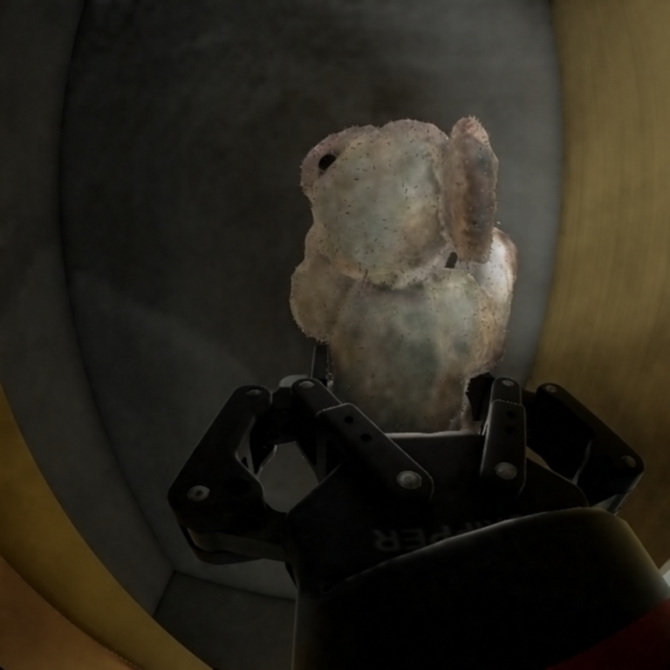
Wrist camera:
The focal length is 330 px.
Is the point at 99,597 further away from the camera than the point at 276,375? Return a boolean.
False
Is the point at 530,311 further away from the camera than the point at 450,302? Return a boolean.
True
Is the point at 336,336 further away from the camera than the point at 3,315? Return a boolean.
False
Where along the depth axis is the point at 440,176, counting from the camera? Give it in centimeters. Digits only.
8.2
